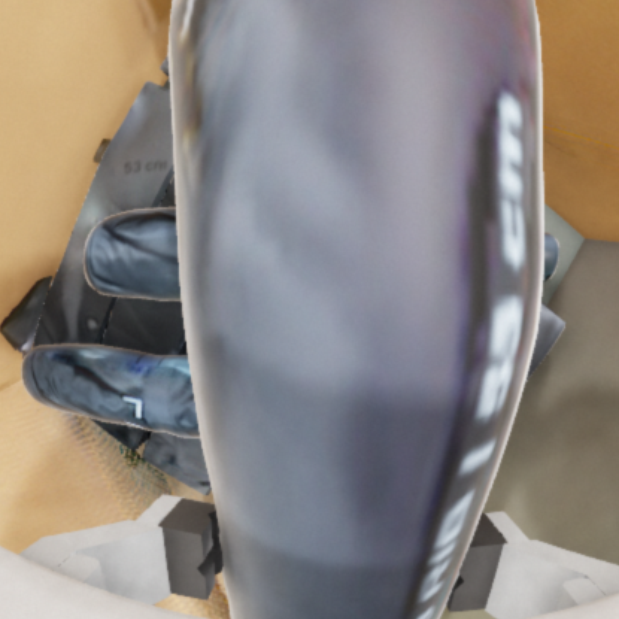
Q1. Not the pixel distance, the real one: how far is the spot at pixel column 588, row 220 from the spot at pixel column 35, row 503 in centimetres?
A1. It comes to 44.1 centimeters.

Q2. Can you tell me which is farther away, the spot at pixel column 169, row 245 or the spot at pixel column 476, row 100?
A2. The spot at pixel column 169, row 245, I'd say.

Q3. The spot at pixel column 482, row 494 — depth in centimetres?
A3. About 5.1 centimeters.

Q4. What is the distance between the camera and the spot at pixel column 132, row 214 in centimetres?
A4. The spot at pixel column 132, row 214 sits about 21.3 centimeters away.

